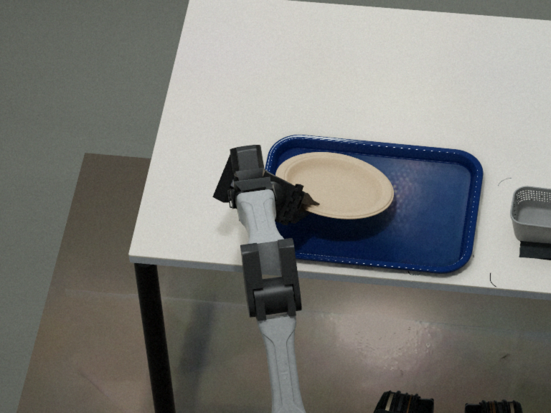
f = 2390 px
**Question:** Roughly how much farther back than point (303, 149) is point (65, 139)? Use feet. Digits only.
**Answer:** 3.4

**Question:** Give me the depth of point (531, 207). Use feet. Digits only.
**Answer:** 14.9

**Question:** How far off is point (15, 216) from whoever took this picture? Use feet. Digits only.
**Answer:** 18.2

**Question:** Could you estimate how far point (453, 151) is from the camera? Use feet. Digits only.
**Answer:** 15.1

